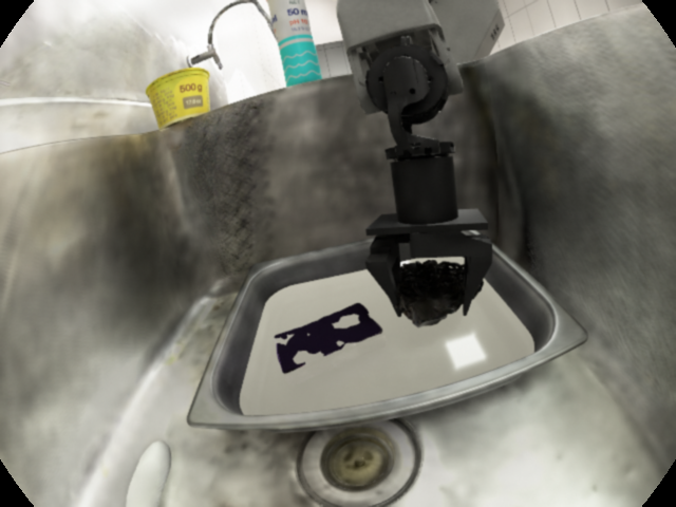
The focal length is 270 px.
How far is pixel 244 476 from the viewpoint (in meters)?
0.16

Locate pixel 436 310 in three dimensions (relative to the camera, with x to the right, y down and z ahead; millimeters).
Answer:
(90, 51, 233)

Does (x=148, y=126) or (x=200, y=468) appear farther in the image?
(x=148, y=126)

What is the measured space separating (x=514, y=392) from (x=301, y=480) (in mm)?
196

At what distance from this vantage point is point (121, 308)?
0.25m

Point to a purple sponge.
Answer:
[365, 330]

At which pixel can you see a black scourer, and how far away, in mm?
(425,294), 256 mm

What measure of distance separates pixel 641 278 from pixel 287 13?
553 mm

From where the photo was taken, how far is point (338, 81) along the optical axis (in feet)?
1.13

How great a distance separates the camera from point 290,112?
1.189 feet

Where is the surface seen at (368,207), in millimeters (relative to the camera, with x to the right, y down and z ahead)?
(47, -72, 419)

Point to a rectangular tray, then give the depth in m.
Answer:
[399,385], 0.205 m

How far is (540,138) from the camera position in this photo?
0.23 meters

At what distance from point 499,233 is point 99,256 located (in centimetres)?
54.3

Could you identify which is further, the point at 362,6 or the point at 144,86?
the point at 144,86

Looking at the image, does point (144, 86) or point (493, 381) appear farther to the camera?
point (144, 86)

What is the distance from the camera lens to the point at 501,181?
335 millimetres

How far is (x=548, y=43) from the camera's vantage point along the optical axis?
15.3 centimetres

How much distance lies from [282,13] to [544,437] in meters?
0.61

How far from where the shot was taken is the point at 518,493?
0.346 feet

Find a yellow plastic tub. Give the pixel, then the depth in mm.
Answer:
(187, 85), 332 mm

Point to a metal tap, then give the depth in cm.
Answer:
[194, 60], 63.3 cm
